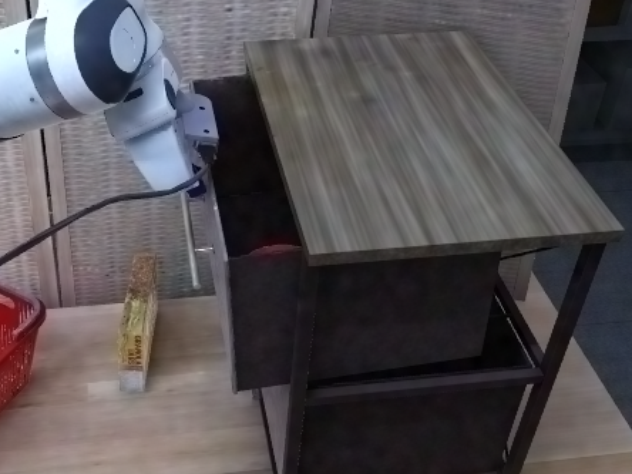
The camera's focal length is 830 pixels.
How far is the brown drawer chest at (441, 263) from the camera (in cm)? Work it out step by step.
Physical size ≈ 38.3 cm
Edge pixels: (215, 289), (606, 245)
Size in pixels = √((606 - 215)² + (289 - 245)²) = 393 px
Depth = focal length · physical size / size in pixels = 830 · 38.3 / 393 = 80.9 cm
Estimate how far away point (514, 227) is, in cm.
78.0
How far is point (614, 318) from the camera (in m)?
2.414
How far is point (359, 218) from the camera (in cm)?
78.7
